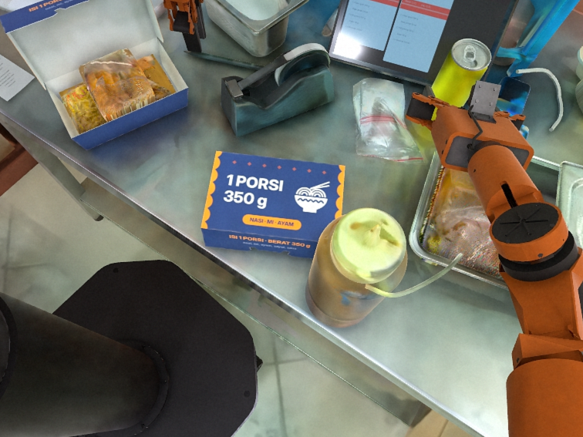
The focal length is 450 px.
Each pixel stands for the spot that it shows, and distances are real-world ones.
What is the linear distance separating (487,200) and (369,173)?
0.940ft

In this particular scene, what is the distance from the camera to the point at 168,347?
0.978 meters

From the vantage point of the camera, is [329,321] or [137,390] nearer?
[329,321]

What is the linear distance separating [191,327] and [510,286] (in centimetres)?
78.0

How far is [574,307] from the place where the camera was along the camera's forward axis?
0.301m

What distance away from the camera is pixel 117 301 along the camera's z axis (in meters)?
1.011

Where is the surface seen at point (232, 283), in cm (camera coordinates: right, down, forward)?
(-16.3, 17.9, 125.3)

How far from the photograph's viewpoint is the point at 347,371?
1176 millimetres

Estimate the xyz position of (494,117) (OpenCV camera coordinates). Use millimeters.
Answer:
(226, -112, 506)

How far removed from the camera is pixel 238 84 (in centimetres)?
61.8

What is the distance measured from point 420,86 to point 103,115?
0.474m

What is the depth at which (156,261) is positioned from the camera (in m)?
1.050

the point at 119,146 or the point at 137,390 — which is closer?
the point at 119,146

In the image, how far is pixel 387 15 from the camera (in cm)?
68.0

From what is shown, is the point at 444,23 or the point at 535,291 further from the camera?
the point at 444,23

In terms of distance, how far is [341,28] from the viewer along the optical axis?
0.700 metres

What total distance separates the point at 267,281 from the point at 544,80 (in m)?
0.552
